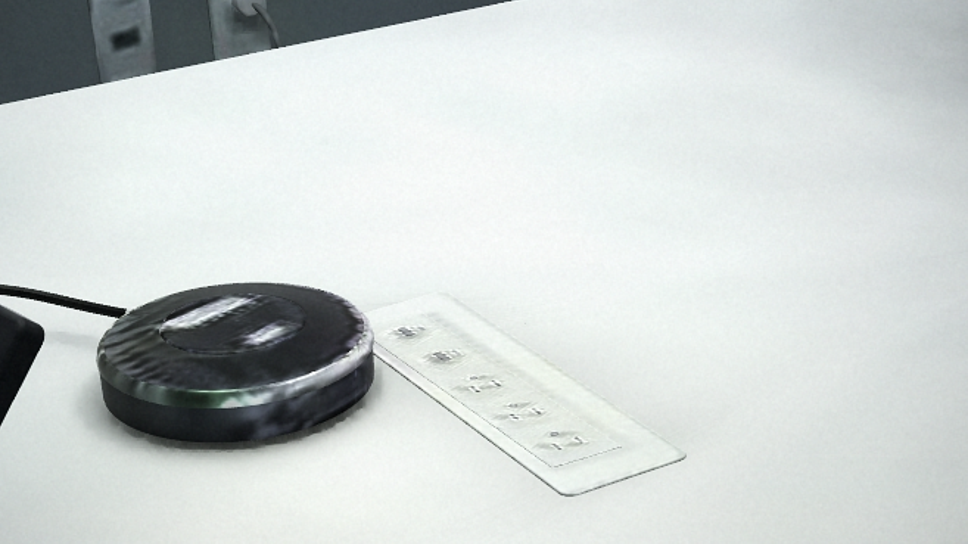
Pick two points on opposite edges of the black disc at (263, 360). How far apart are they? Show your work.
True size ≈ 13.4 cm
Edge pixels: (98, 371), (373, 353)
Size in pixels = sqrt((373 - 98)^2 + (371 - 353)^2) = 276 px
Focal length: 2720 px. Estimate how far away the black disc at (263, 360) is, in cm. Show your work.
Depth = focal length * true size / size in pixels = 2720 * 13.4 / 276 = 132.1 cm
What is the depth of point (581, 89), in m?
1.752
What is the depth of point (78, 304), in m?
1.414
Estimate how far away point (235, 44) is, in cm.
297.0
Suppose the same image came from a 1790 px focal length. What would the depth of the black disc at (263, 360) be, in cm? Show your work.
Depth = focal length * true size / size in pixels = 1790 * 13.4 / 276 = 86.9 cm
